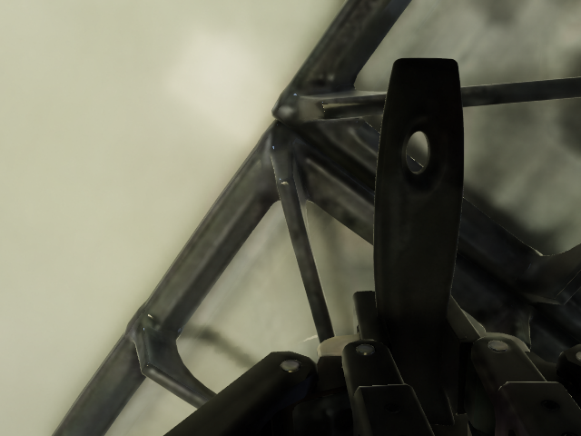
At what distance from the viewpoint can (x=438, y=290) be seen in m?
0.14

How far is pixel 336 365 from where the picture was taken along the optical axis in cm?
12.5

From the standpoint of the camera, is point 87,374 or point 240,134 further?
point 87,374

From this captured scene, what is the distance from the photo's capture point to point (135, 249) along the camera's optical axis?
22.8cm

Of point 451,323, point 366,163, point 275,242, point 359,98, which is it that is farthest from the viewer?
point 275,242

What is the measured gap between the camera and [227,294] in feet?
0.85

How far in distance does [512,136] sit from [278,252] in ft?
0.41

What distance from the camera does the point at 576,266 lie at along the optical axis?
0.19m

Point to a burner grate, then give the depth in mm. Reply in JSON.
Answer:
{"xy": [561, 282], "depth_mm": 193}

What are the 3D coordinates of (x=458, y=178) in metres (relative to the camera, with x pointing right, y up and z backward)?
(0.043, 0.010, -0.129)

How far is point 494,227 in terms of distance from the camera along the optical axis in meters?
0.22

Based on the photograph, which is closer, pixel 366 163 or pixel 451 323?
pixel 451 323

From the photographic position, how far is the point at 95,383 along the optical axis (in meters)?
0.24

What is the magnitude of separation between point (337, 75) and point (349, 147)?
0.03m

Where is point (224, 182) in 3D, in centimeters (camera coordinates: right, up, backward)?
(-2.8, 1.5, -21.8)

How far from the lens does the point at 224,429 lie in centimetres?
9.5

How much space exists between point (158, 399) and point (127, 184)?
127mm

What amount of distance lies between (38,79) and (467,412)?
20.0 cm
